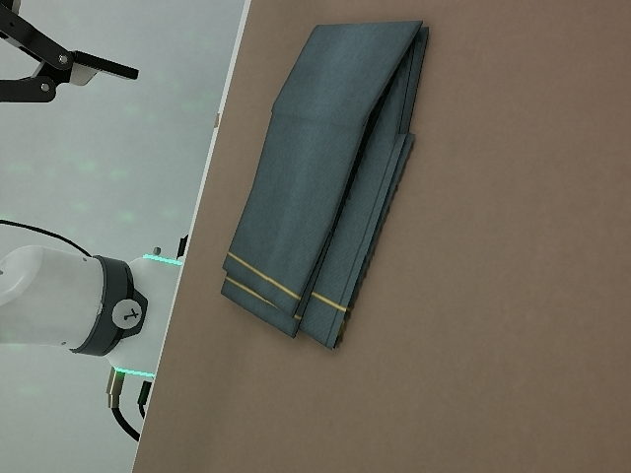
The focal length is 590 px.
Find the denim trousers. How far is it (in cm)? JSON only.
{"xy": [371, 97], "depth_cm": 41.9}
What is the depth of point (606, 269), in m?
0.286
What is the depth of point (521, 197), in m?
0.333
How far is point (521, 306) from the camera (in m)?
0.316
